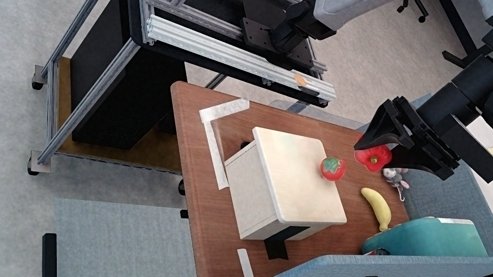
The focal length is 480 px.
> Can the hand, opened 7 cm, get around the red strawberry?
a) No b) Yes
b)
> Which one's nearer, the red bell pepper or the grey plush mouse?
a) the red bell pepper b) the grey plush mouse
a)
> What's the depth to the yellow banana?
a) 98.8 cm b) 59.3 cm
a)
